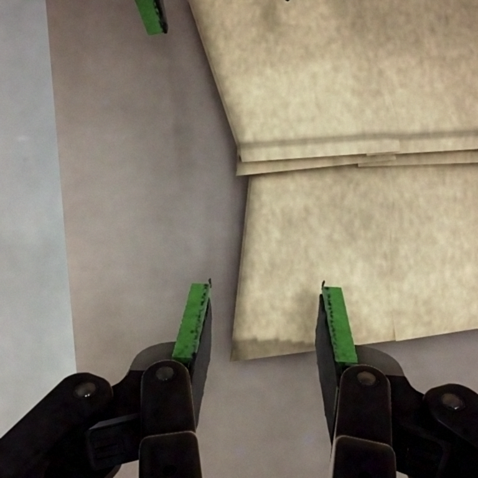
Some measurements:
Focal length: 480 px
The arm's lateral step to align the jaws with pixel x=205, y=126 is 27 mm left.
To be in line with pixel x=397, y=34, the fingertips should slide 49 mm right.
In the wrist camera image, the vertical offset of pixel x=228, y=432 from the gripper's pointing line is 80 mm down.
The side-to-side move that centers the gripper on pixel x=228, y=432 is 14 mm left.
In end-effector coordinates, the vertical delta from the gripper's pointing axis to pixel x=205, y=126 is 43 mm up.
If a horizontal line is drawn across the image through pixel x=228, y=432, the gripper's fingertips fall above it.
